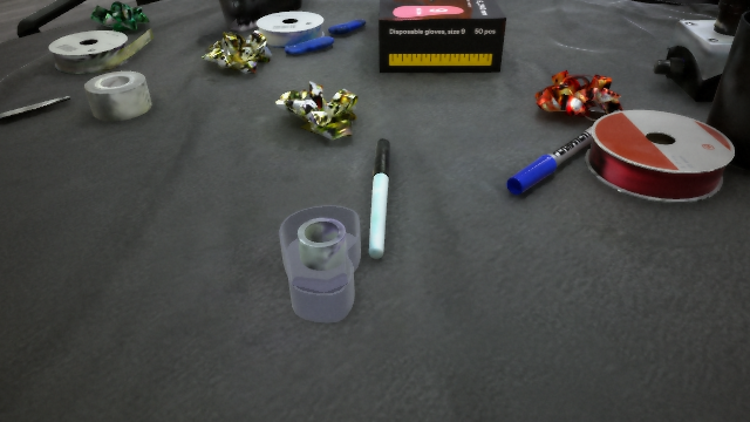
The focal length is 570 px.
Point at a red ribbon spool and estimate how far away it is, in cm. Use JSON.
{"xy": [652, 152], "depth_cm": 41.2}
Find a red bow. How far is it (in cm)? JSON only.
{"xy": [572, 90], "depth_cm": 52.9}
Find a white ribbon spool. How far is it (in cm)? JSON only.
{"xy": [80, 55], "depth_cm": 60.6}
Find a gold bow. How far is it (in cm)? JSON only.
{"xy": [226, 52], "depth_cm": 63.5}
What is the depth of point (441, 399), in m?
0.274
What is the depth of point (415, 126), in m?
0.510
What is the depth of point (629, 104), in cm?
54.2
